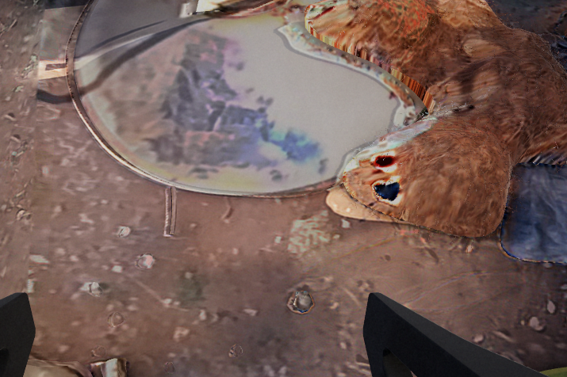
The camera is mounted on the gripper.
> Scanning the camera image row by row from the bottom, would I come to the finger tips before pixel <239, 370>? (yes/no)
No.
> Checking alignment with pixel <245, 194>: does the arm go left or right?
Right.
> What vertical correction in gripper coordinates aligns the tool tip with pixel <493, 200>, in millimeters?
119 millimeters down.
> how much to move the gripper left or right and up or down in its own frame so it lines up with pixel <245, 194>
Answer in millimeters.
34 millimeters right; 158 millimeters down.
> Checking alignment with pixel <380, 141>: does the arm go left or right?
Right.
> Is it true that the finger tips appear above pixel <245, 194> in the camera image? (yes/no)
No.
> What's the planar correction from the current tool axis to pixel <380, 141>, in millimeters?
181 millimeters right; 83 millimeters down.
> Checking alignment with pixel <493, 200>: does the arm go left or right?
Right.
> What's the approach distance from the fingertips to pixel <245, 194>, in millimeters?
410 millimeters.
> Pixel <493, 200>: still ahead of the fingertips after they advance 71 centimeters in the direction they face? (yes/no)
No.
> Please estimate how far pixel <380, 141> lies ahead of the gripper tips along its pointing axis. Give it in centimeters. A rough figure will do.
39 centimeters.
